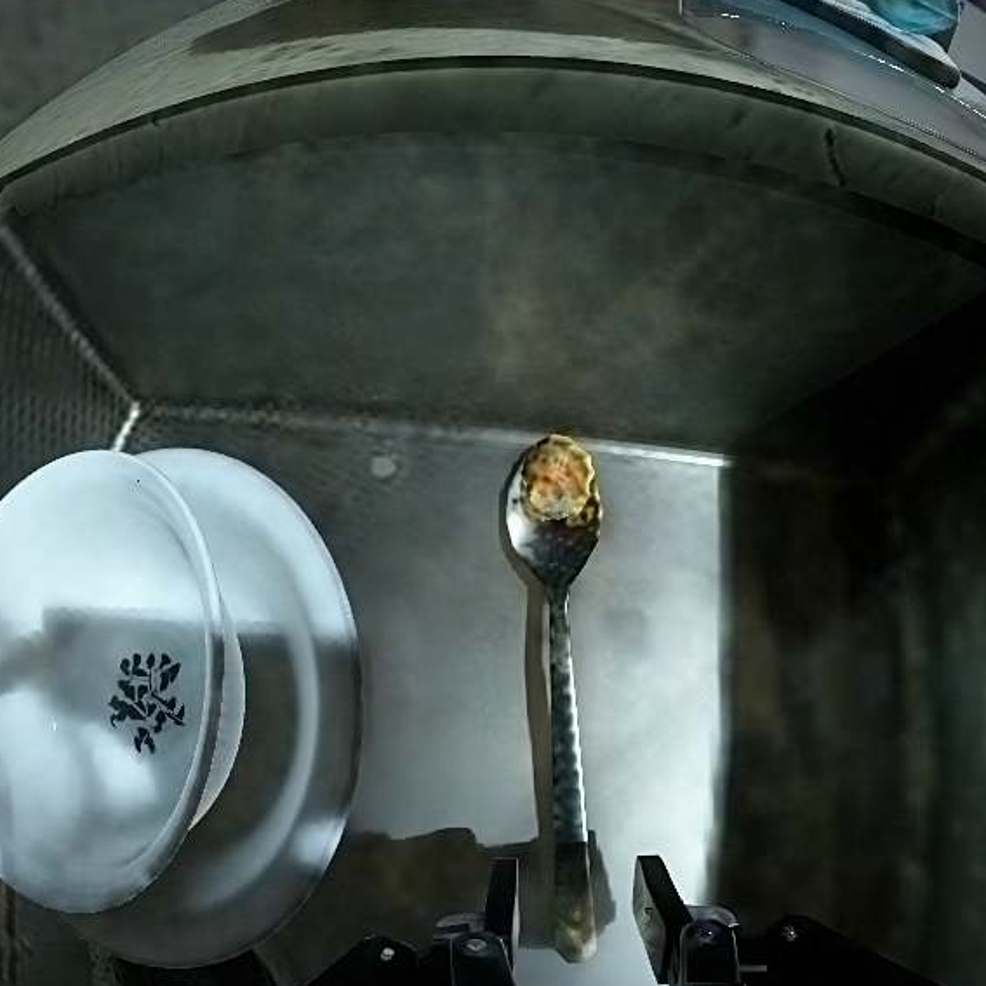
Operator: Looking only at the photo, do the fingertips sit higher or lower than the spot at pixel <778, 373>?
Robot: lower
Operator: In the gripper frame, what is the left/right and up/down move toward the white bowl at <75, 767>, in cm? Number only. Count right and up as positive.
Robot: -18.9, 1.0
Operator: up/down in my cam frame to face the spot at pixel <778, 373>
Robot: up
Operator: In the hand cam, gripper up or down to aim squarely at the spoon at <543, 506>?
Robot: up
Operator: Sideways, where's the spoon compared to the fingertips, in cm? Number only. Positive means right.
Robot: -0.9
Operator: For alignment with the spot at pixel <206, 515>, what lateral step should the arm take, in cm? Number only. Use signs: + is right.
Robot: -13.2
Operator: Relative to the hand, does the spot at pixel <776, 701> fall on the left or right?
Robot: right
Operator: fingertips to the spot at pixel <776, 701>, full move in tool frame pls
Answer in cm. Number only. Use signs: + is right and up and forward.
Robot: 7.7, 4.2, 3.9
